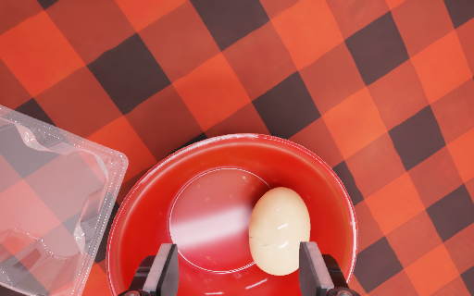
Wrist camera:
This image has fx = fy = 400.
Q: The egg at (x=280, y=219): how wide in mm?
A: 40
